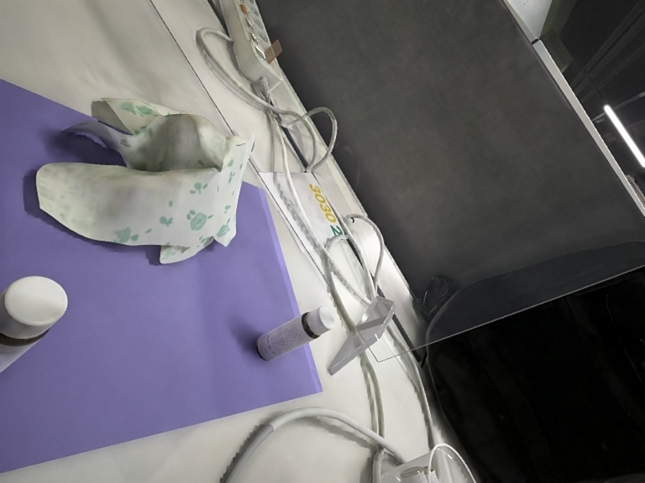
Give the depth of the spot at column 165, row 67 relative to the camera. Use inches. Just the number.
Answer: 17
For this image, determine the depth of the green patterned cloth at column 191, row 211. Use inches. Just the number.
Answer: 11
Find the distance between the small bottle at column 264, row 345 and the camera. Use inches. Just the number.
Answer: 13
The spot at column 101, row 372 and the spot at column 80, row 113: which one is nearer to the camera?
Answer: spot at column 101, row 372
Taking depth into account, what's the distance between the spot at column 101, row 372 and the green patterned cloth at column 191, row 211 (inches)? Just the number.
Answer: 5
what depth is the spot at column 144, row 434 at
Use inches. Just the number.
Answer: 9
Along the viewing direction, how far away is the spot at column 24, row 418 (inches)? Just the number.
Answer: 7
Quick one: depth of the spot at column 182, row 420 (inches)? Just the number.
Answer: 10
